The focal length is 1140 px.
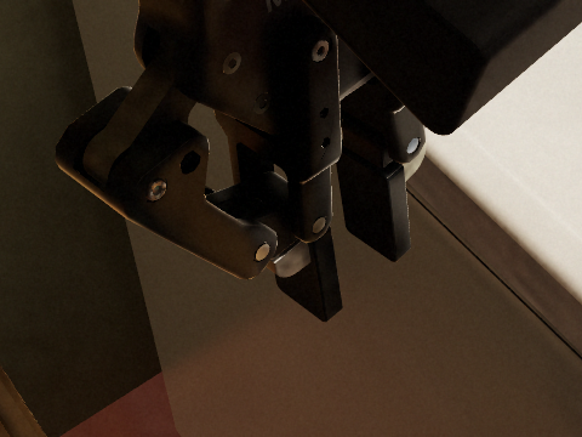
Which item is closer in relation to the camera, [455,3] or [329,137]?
[455,3]

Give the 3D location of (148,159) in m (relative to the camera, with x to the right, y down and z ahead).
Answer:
(-0.030, -0.012, 0.239)

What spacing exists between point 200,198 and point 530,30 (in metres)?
0.126

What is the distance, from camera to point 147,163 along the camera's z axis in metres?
0.239

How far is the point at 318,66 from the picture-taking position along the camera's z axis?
0.826 ft

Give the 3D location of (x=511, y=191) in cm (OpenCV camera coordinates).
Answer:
(9.1, -1.1, 46.7)

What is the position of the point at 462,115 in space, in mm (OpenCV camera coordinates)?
(22, -13, 147)

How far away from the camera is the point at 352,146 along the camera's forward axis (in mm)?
317

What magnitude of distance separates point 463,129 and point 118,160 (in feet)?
0.910

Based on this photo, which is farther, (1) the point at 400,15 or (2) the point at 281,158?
(2) the point at 281,158

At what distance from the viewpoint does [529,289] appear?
0.469m

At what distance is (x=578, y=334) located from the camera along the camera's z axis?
1.488 feet

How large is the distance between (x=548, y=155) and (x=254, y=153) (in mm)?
224

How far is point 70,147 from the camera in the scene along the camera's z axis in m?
0.248

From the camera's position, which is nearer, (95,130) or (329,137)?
(95,130)

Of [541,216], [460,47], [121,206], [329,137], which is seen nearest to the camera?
[460,47]

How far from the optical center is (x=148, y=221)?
0.244 metres

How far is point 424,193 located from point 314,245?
0.211 metres

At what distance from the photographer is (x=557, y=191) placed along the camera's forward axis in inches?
18.65

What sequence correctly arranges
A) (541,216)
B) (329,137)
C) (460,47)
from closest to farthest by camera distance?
(460,47) < (329,137) < (541,216)

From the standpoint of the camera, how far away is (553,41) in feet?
0.513
